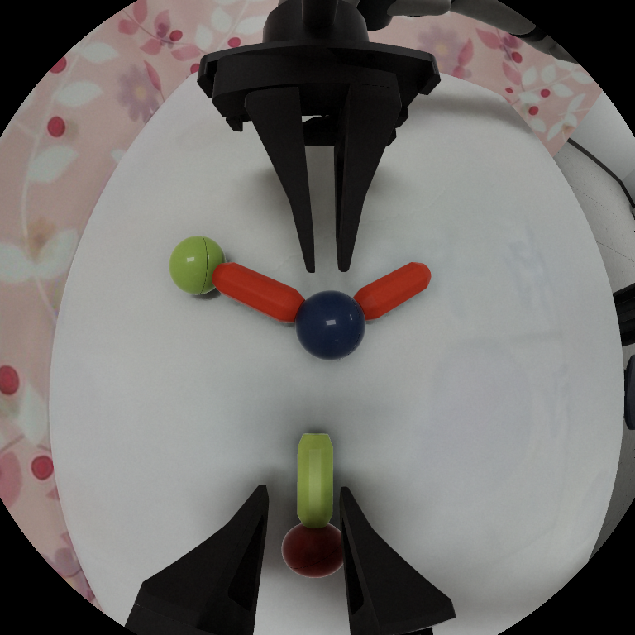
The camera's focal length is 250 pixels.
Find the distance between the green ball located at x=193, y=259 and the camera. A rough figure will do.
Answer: 5 in
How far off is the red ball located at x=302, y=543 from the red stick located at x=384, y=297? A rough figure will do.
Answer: 5 in
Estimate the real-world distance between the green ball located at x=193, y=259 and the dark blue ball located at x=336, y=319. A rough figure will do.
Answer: 3 in
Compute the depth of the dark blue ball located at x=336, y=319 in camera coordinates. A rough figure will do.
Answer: 4 in
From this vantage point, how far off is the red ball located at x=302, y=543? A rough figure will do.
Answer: 3 in
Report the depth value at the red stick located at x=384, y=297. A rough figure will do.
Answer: 5 in
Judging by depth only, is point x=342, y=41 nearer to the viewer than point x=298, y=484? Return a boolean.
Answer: true
